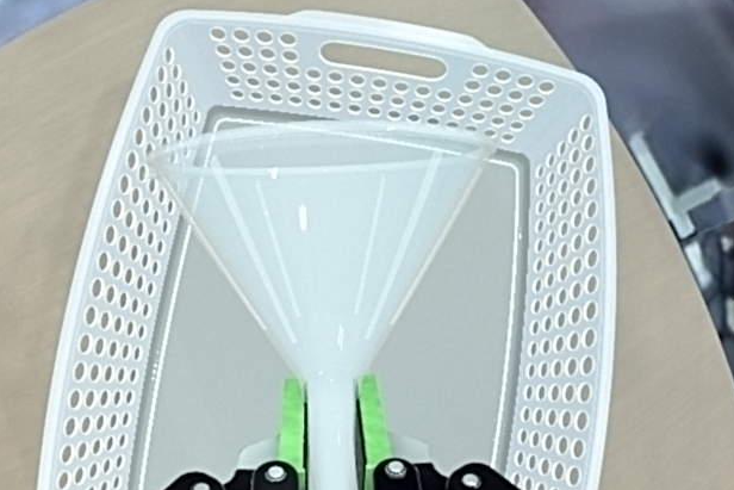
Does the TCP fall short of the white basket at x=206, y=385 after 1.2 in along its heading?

yes

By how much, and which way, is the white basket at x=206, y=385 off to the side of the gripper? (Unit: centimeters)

That's 6.0 cm to the left.

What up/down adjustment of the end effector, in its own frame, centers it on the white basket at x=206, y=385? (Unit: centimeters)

It's 4.1 cm down.

